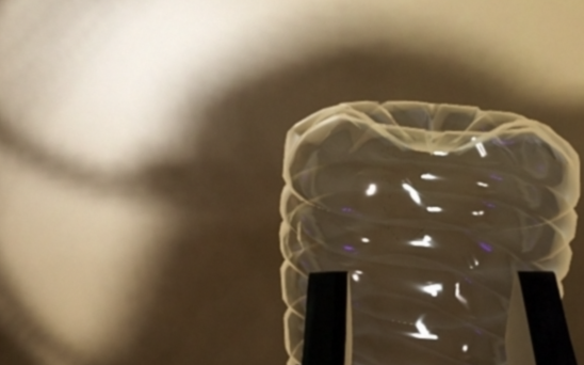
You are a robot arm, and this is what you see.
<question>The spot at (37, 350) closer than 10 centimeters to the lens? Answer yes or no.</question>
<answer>No.</answer>
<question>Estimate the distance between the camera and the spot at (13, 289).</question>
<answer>21 centimeters.</answer>
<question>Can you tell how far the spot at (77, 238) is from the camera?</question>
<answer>20 centimeters.</answer>
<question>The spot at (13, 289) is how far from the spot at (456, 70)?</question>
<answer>13 centimeters.</answer>
